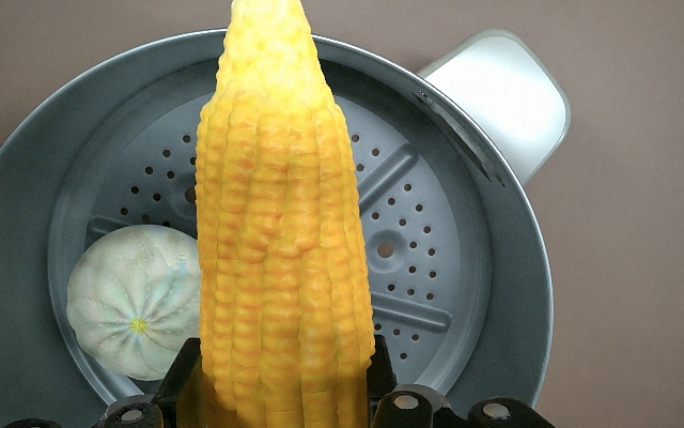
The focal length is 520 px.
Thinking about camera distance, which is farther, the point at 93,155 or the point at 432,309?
the point at 432,309

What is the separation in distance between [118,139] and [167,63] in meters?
0.062

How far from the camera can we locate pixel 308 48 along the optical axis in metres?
0.126

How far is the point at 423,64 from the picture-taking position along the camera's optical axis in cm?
27.4

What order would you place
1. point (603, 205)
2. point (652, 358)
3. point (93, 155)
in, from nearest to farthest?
1. point (93, 155)
2. point (603, 205)
3. point (652, 358)

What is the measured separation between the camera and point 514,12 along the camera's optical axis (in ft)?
0.887

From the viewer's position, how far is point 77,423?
267 millimetres

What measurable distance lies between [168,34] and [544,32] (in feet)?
0.637

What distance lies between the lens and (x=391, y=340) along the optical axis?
0.989ft

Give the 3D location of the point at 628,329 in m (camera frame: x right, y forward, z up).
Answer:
(0.171, 0.312, -0.069)

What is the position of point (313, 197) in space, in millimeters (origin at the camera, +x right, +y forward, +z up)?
(-7, 120, 4)

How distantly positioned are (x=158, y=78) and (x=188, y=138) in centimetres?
3.4

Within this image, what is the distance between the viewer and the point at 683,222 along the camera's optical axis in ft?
0.981

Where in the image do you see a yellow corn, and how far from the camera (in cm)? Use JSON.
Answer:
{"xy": [291, 133], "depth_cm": 11.9}

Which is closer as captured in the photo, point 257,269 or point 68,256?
point 257,269

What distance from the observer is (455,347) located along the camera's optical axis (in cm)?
30.1

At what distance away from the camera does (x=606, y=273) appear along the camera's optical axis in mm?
303

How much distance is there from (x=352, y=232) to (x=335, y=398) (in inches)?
1.60
